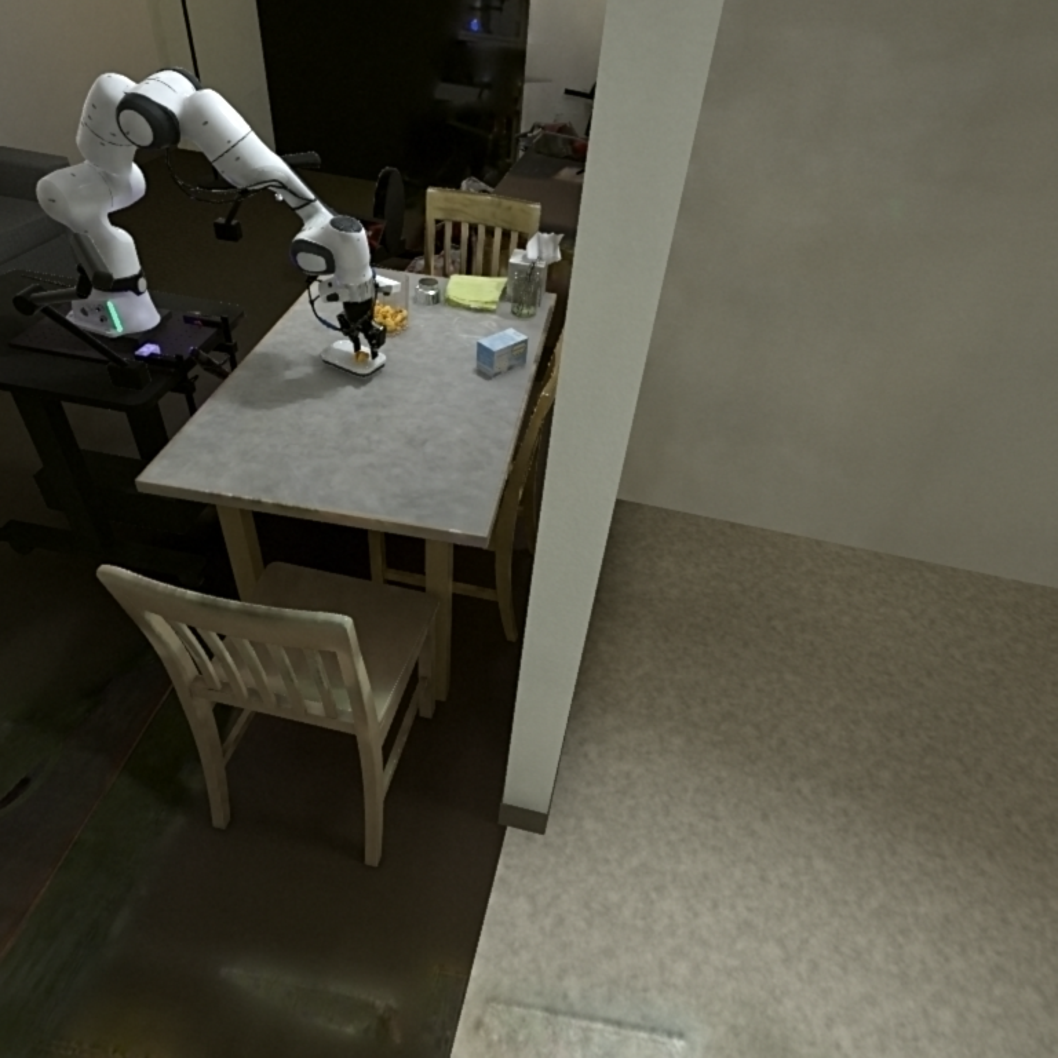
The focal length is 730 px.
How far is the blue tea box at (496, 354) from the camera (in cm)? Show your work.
Real span ~ 14.9 cm
Endpoints: (476, 362), (527, 342)
Apparent span = sqrt((527 - 476)**2 + (362 - 342)**2) = 55 px
Depth = focal length * real span / apparent span = 730 * 14.9 / 55 = 197.8 cm
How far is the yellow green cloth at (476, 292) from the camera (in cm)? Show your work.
Real span ~ 16.6 cm
Endpoints: (446, 290), (499, 294)
Apparent span = sqrt((499 - 446)**2 + (294 - 290)**2) = 53 px
Depth = focal length * real span / apparent span = 730 * 16.6 / 53 = 228.6 cm
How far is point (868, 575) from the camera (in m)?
2.639
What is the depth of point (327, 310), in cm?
217.2
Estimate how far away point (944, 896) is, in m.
1.798
